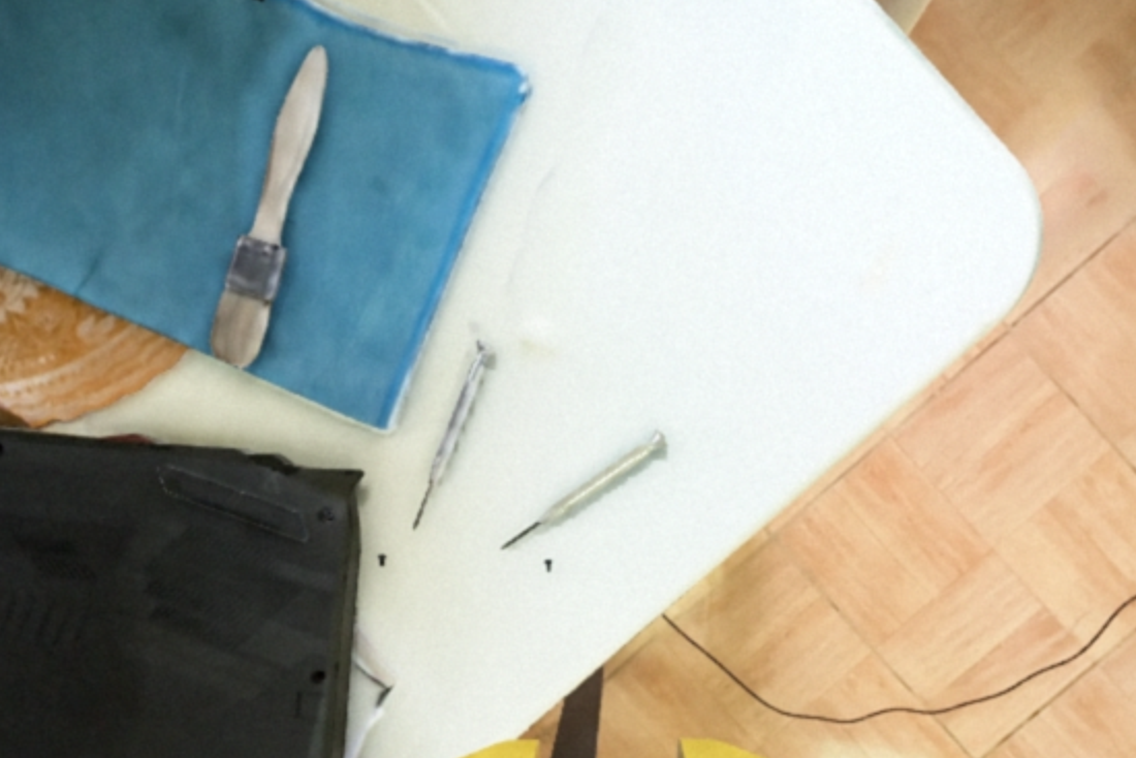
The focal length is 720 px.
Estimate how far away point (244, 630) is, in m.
0.362
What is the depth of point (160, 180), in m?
0.371
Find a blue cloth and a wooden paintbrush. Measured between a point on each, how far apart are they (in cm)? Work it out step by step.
Blue cloth: pixel (108, 77), depth: about 37.0 cm
Wooden paintbrush: pixel (288, 143), depth: about 35.9 cm
Difference in the image plane: about 10.3 cm
Depth difference = 37.0 - 35.9 = 1.1 cm
Straight-line distance = sqrt(difference in the image plane^2 + depth difference^2) = sqrt(10.3^2 + 1.1^2) = 10.4 cm
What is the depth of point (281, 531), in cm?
35.5
